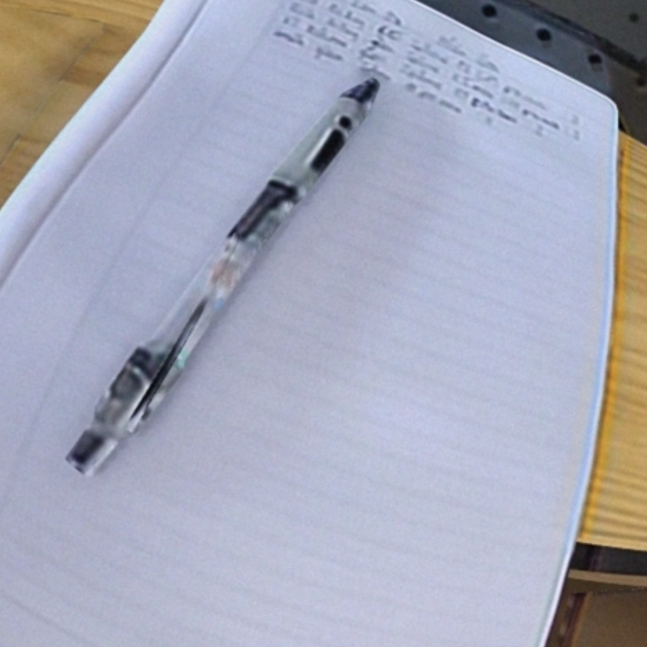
Prompt: is pixel x=229, y=119 closer than 10 cm to the camera
True or false?
Response: False

Prompt: Depth of pixel x=193, y=103 from the viewer? Give it in centimeters.
Response: 14.3 cm

Prompt: What distance separates pixel x=534, y=103 from the camera? Give it in centimeters.
Response: 16.0 cm

Prompt: What distance separates pixel x=144, y=265 from the camera? Give it in centimeters.
Response: 12.5 cm

Prompt: Tell me the distance from the camera to pixel x=137, y=243. Give it in centimeters.
Response: 12.7 cm

Prompt: Quick one: pixel x=226, y=76 nearer the lens than pixel x=516, y=588? True or false?
Response: False

